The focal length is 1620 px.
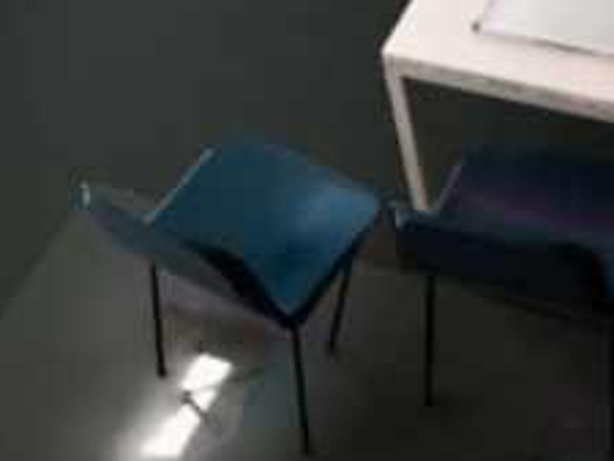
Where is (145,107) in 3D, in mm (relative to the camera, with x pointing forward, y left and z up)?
(4813, 478, 365)

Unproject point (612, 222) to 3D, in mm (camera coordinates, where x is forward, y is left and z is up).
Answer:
(3661, -683, 18)

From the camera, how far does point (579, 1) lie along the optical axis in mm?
3698

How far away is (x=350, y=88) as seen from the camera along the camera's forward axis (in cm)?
470.4

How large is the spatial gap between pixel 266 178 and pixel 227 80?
949mm

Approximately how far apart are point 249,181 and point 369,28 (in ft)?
3.517

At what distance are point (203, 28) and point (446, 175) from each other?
3.289ft

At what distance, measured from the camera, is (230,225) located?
387.9 centimetres

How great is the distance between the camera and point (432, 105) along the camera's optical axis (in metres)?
4.604

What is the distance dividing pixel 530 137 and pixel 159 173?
3.446 ft

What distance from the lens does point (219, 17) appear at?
499.6 centimetres

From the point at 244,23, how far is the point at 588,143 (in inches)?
45.88

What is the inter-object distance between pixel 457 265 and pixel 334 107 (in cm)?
130.7

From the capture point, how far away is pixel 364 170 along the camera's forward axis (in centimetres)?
450.0

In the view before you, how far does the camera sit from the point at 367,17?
487.4 cm

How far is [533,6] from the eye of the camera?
12.188 ft

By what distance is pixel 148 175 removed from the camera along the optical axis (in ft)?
15.220

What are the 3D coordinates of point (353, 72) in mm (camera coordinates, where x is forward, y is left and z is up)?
(4743, -135, 461)
